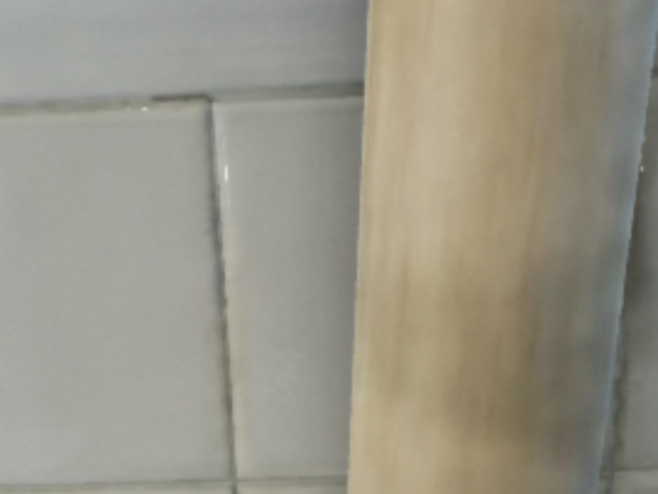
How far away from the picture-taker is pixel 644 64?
0.428 feet

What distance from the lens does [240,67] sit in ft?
0.564

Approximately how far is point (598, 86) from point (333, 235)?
78mm

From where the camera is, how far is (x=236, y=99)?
0.572 ft

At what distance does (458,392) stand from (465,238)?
31 mm

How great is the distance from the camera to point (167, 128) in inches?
6.79

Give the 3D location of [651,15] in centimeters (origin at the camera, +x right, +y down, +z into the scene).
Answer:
(5.8, -4.2, 13.0)

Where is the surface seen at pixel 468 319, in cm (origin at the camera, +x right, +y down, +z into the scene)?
(2.6, 1.4, 12.9)

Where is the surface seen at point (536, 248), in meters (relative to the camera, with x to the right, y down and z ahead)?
(0.037, 0.001, 0.126)

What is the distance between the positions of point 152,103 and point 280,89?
0.034 meters

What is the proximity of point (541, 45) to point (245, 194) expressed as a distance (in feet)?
0.277

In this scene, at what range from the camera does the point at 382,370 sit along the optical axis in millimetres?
141

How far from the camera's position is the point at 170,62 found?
170 mm

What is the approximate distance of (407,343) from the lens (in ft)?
0.444

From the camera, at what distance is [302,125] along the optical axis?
17.5 centimetres

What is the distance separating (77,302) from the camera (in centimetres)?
17.8
